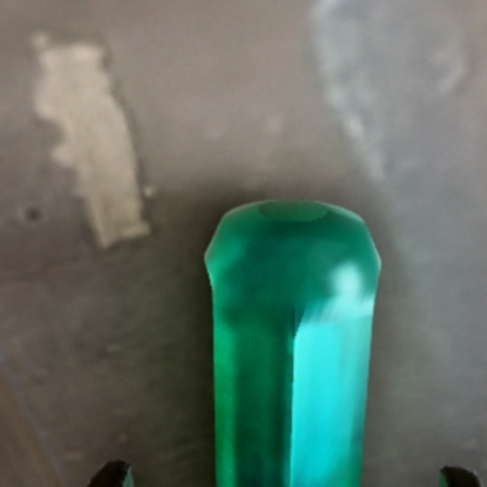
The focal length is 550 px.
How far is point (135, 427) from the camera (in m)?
0.108
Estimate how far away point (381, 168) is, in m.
0.093
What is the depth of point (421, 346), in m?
0.100
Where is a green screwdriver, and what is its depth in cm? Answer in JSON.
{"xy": [306, 301], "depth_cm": 6.9}
